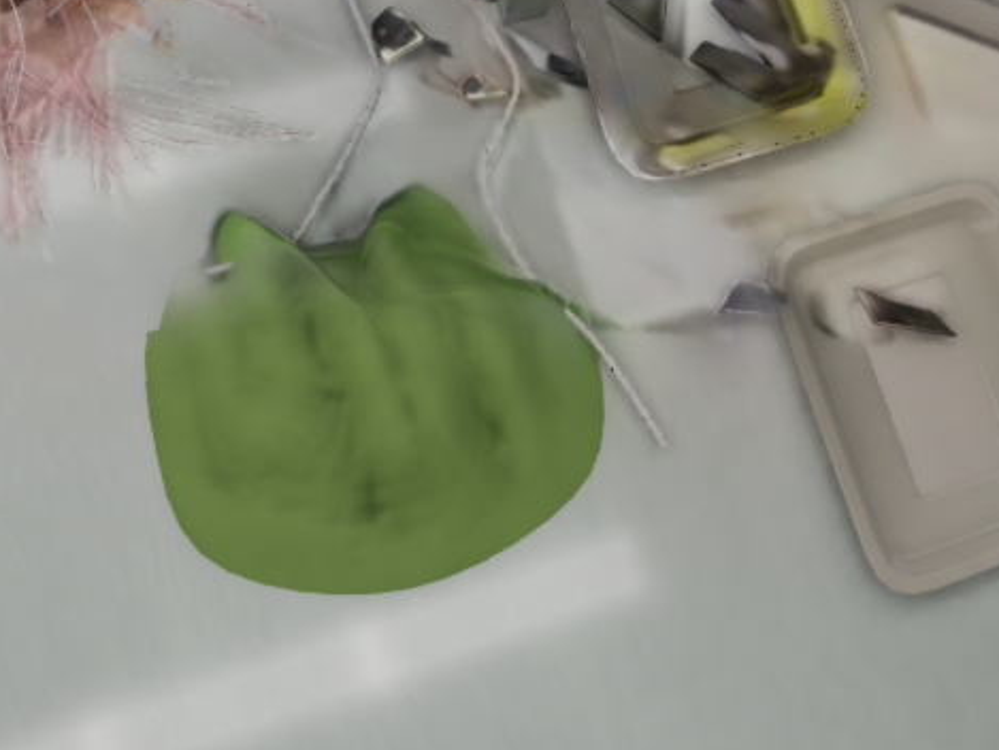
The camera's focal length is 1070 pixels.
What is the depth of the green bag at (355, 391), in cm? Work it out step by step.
Physical size ~ 28.7 cm
Endpoints: (151, 425), (596, 351)
Size in pixels = sqrt((596 - 151)**2 + (425 - 351)**2) = 451 px
Distance from the camera = focal length * physical size / size in pixels = 1070 * 28.7 / 451 = 68.1 cm
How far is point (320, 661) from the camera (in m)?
0.658
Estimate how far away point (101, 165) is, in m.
0.686
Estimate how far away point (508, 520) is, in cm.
68.0
